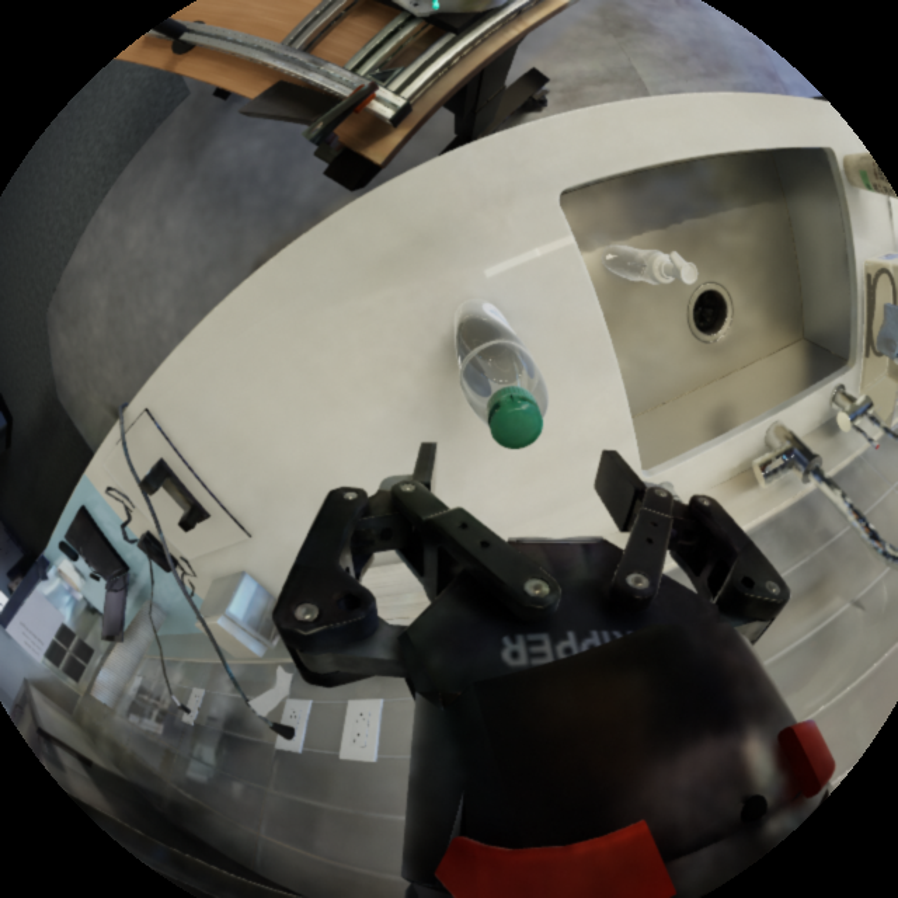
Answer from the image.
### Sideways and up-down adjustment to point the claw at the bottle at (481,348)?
Move the gripper 14 millimetres to the left and 41 millimetres up.

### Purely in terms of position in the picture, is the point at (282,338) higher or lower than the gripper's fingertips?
In the picture, the point at (282,338) appears higher than the gripper's fingertips.

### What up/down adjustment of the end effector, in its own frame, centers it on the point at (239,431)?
The up/down move of the end effector in its own frame that lines it up with the point at (239,431) is 93 millimetres down.

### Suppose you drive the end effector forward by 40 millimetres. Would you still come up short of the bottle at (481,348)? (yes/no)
yes

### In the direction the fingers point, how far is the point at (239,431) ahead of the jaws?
Approximately 257 millimetres.

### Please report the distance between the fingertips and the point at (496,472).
Distance is 308 millimetres.

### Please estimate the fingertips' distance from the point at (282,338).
340 millimetres.

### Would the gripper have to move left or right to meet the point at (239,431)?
For the point at (239,431), it's left.

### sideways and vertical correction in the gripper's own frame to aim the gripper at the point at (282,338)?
In the gripper's own frame, pointing the fingers straight at the point at (282,338) calls for a shift of 236 millimetres to the left and 33 millimetres up.

